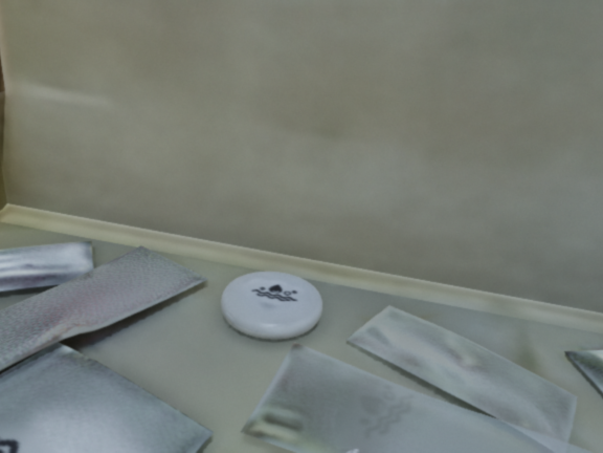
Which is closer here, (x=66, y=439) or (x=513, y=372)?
(x=66, y=439)

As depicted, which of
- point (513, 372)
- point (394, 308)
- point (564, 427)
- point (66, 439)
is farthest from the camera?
point (394, 308)

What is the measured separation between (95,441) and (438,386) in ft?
0.361

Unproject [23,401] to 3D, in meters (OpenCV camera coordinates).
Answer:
(-0.078, 0.049, 0.137)

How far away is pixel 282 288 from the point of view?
204 millimetres

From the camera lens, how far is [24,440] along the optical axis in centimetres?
12.5

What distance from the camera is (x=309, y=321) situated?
188 mm

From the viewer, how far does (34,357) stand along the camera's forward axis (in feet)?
0.510

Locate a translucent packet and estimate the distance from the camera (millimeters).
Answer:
(411, 338), 186 millimeters

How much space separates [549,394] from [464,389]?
0.109 ft

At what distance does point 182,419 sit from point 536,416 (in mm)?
116

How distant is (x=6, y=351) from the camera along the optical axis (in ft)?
0.488

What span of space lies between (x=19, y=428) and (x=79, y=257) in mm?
99

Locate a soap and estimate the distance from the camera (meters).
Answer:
(250,296), 0.196 meters

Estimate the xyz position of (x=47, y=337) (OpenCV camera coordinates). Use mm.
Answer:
(-82, 36, 158)

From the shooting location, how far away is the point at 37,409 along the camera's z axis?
134 mm

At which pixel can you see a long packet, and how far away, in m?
[143,277], 0.203 m

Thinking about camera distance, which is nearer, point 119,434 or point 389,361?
point 119,434

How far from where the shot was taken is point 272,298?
0.646ft

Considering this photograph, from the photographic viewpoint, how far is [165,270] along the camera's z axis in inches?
8.39
